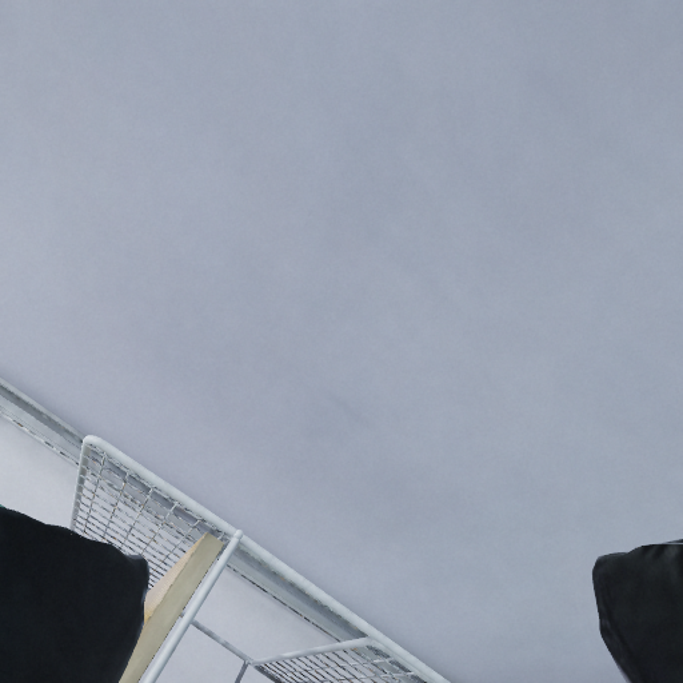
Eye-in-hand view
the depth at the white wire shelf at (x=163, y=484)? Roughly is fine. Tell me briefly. Roughly 0.20 m from the viewpoint.
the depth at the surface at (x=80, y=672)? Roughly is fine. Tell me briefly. Roughly 0.06 m from the viewpoint.
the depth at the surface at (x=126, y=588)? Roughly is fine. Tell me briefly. Roughly 0.07 m from the viewpoint.
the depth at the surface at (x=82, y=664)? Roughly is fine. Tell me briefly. Roughly 0.06 m from the viewpoint.
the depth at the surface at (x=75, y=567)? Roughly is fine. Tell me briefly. Roughly 0.06 m from the viewpoint.
